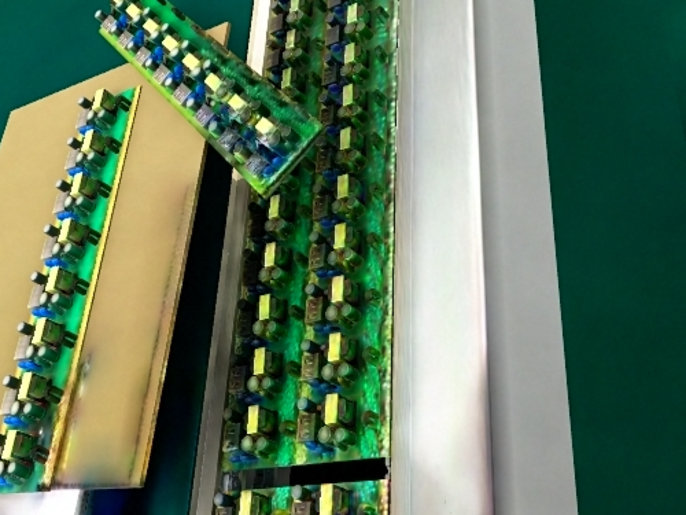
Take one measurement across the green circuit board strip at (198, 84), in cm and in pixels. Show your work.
Actual size ≈ 4.6 cm
Edge pixels: (177, 111), (228, 50)
Apparent size = √((228 − 177)² + (111 − 50)²) = 80 px
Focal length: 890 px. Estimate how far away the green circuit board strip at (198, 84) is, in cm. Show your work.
Depth = focal length × actual size ÷ apparent size = 890 × 4.6 ÷ 80 = 51.2 cm
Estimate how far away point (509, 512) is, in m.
0.373
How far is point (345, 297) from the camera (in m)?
0.448
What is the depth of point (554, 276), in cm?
49.8
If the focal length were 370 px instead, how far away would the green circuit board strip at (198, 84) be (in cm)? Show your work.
Depth = focal length × actual size ÷ apparent size = 370 × 4.6 ÷ 80 = 21.3 cm
